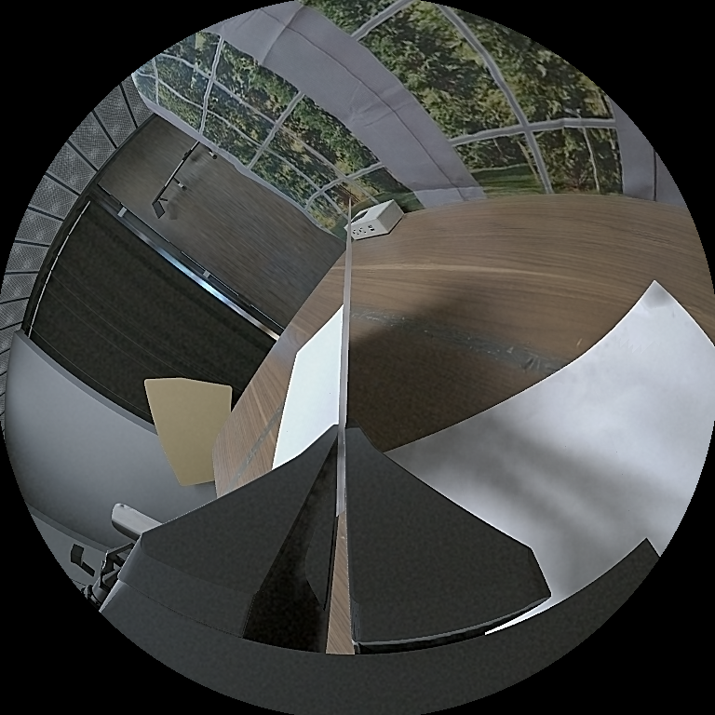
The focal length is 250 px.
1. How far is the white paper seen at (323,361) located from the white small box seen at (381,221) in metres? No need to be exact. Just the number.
0.35
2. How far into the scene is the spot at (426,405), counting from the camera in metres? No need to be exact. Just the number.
0.22
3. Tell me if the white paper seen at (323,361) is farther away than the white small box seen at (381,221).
No
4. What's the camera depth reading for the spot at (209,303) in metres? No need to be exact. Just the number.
1.45
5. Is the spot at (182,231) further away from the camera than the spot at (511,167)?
Yes
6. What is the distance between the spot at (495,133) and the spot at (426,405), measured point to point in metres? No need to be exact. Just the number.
0.35
